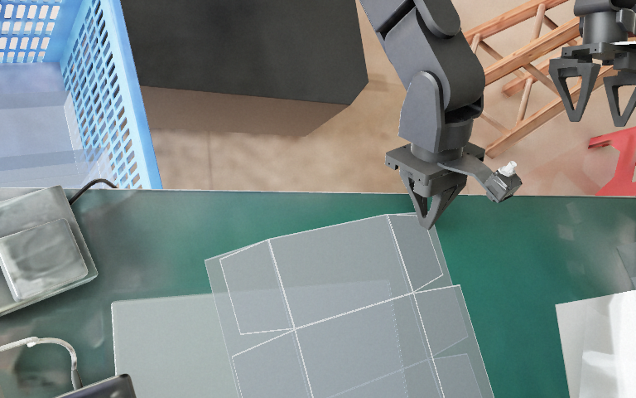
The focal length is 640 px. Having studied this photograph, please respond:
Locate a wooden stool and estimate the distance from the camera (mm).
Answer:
(542, 118), 1773 mm

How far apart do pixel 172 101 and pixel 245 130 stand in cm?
25.4

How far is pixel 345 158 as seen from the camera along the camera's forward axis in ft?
5.543

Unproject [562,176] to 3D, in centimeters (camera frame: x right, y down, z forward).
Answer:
(81.0, -7.5, 212.2)

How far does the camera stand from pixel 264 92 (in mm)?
1323

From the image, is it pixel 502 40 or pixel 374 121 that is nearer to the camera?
pixel 374 121

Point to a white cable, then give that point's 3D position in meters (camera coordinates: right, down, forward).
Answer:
(32, 341), at (-0.207, 0.103, 0.464)

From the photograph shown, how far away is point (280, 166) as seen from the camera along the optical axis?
158.2 centimetres

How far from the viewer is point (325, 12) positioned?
1.465 m

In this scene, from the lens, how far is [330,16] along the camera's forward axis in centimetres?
146.9

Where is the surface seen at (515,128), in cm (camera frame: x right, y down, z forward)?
(57.3, -20.3, 186.1)

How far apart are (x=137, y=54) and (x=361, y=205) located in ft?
2.173

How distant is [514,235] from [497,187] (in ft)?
0.749

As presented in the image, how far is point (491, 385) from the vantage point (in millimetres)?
769

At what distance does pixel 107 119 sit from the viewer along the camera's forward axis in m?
1.130

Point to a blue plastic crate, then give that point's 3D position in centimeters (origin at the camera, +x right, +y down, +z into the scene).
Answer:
(74, 25), at (-46.2, -33.0, 121.9)

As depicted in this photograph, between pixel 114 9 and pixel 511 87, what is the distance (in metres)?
1.370

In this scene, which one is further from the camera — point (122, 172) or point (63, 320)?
point (122, 172)

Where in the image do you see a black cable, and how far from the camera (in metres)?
[104,181], 0.620 metres

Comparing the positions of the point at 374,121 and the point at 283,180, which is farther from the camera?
the point at 374,121

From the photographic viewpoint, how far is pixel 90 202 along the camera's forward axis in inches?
23.18
